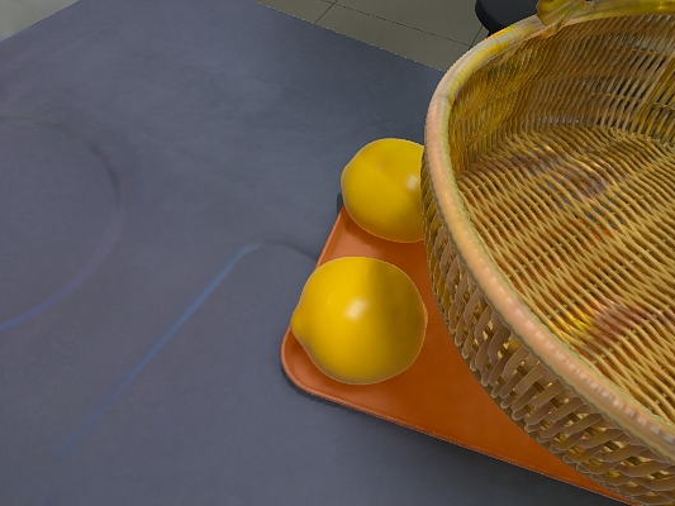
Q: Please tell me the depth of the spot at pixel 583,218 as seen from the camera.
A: 0.257 meters.
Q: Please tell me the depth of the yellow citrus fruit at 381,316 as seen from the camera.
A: 0.273 meters.
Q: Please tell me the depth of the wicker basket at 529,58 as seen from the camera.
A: 0.245 meters.
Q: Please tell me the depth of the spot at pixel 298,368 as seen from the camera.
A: 0.329 meters.
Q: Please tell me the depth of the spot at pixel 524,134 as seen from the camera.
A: 0.293 meters.
